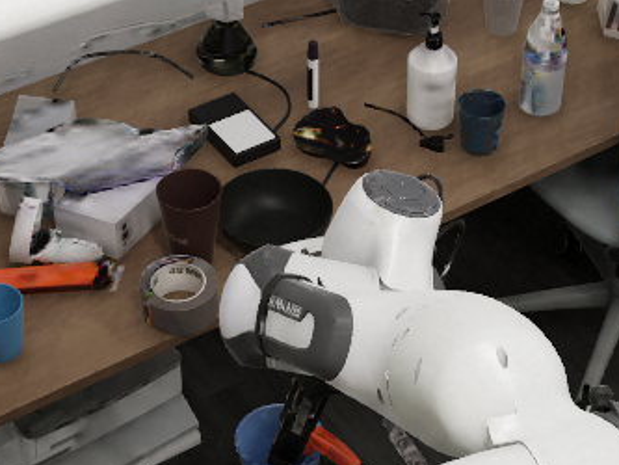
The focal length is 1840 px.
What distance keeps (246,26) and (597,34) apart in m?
0.582

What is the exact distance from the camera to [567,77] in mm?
2946

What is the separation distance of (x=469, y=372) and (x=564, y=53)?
5.600 feet

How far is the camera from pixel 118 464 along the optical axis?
304.9 centimetres

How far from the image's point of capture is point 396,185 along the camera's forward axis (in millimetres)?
1533

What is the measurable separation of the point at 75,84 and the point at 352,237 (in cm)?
147.7

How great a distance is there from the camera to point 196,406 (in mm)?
3395

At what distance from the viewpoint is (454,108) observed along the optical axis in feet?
9.463

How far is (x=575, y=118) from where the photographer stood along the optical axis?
2.867m

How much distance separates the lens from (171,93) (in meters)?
2.914

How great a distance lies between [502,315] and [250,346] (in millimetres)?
309

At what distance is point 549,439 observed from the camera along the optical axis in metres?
1.146

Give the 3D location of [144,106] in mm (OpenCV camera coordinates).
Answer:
(-258, -196, 2889)

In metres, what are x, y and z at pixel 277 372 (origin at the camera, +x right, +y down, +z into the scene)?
(-0.059, 0.262, 3.457)
